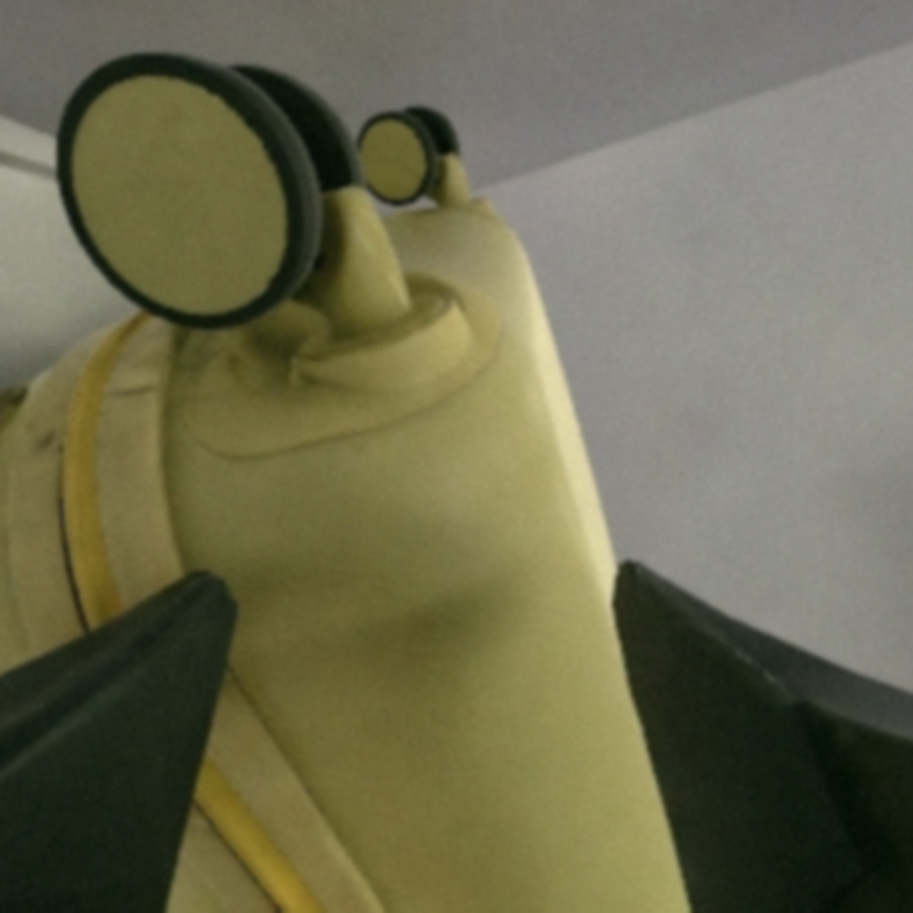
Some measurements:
**Question:** quick check: the spot at column 96, row 198 left or right of the tool tip
**Answer:** left

**Question:** Which way must you shift to be aligned with the spot at column 394, row 17: left or right?
**Answer:** left

